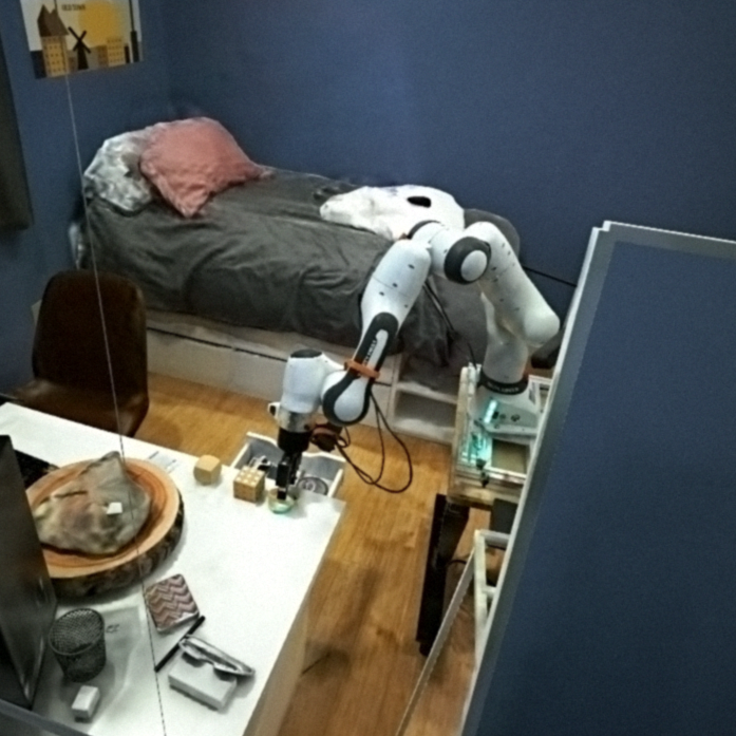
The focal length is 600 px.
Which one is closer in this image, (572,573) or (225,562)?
(572,573)

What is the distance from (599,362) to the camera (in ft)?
2.259

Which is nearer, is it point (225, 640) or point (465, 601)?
point (225, 640)

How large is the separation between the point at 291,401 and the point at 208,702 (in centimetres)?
59.1

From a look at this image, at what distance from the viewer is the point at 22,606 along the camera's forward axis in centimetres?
95.4

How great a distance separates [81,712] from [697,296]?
1.094 metres

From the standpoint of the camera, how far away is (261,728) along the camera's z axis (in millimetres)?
1434

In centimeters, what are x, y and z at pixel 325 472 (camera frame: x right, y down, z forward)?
(-13.1, 32.3, 185.2)

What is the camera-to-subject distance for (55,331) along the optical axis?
2071 mm

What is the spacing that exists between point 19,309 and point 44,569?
1.771m

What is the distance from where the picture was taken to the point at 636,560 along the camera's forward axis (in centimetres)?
75.8

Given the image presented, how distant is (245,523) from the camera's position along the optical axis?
4.485 feet

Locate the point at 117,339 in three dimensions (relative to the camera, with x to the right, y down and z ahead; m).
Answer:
(-0.872, -0.100, 2.078)

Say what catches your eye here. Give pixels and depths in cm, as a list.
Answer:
- wire pen cup (81,672): 104.7 cm
- puzzle cube (251,489): 139.3 cm
- zigzag patterned case (168,599): 117.1 cm

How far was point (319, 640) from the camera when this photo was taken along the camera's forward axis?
1.954 m

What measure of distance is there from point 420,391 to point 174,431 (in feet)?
3.700

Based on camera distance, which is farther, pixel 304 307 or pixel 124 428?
pixel 304 307

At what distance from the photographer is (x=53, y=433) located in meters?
1.542
